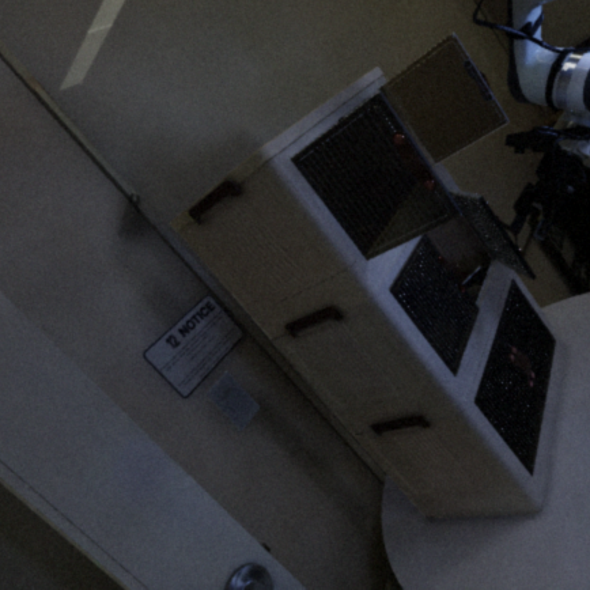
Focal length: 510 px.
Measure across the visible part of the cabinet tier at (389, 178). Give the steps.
True span: about 63.8 cm
Edge pixels: (226, 288), (500, 105)
Span in the image = sqrt((500 - 226)^2 + (288 - 105)^2) = 329 px
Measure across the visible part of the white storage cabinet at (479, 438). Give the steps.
True span: about 52.5 cm
Edge pixels: (416, 505), (566, 347)
Span in the image = sqrt((566 - 416)^2 + (505 - 347)^2) = 218 px
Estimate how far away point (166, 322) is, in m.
1.069
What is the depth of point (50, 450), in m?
0.738
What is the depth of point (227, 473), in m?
1.058
